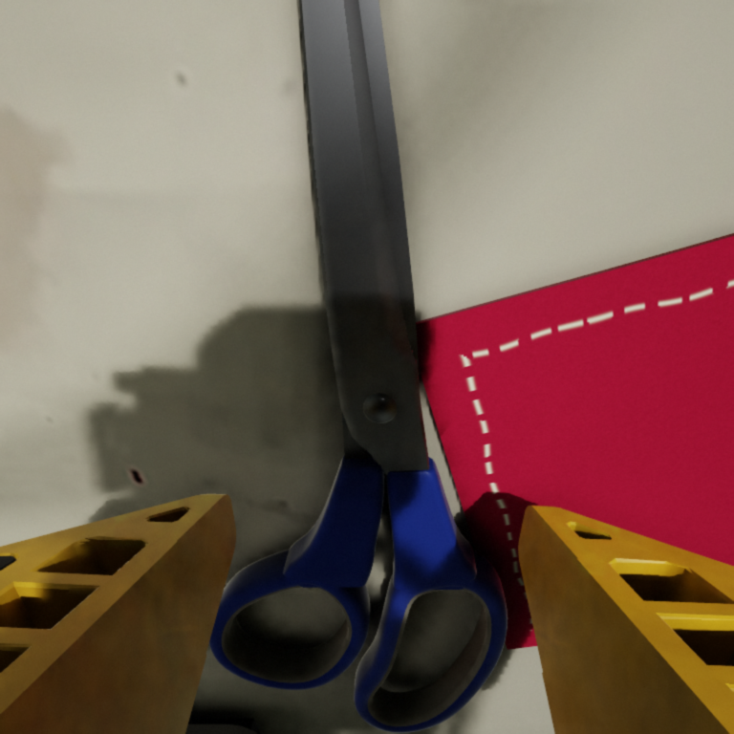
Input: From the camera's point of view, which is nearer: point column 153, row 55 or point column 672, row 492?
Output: point column 153, row 55
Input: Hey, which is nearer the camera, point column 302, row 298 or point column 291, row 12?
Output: point column 291, row 12
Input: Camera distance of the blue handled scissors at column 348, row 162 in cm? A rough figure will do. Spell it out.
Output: seven centimetres
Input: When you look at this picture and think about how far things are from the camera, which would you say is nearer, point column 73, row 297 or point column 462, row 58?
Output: point column 462, row 58
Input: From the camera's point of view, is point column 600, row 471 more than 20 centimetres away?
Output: no
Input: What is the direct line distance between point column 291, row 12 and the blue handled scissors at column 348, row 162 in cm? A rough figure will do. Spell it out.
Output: two centimetres
